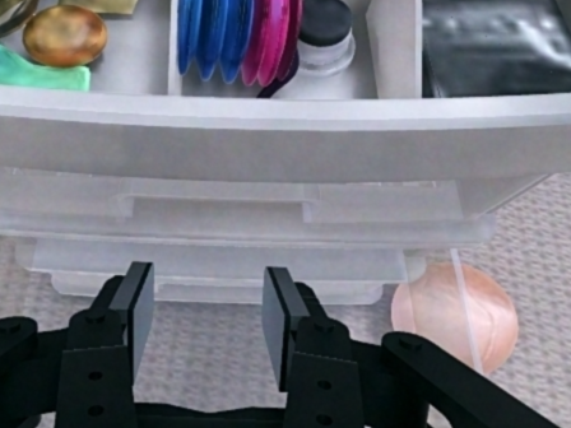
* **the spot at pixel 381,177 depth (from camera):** 5.1 inches
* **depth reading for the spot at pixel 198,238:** 6.7 inches
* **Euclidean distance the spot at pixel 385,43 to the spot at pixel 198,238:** 3.6 inches
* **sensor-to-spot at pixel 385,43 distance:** 5.1 inches
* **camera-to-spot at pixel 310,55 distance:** 5.1 inches
